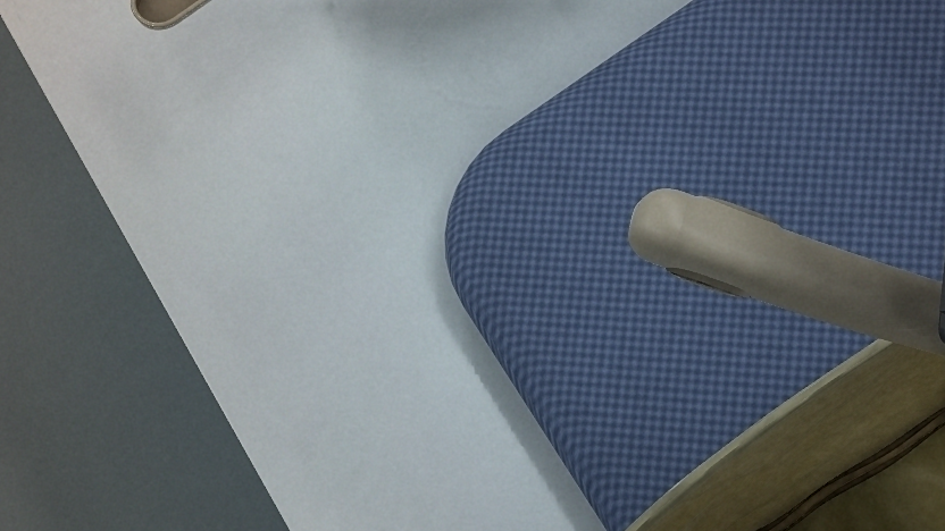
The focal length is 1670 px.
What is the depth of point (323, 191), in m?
1.015
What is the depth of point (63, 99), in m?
1.076
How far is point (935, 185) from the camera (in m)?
0.879
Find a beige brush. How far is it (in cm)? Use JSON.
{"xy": [735, 234], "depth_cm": 53.6}
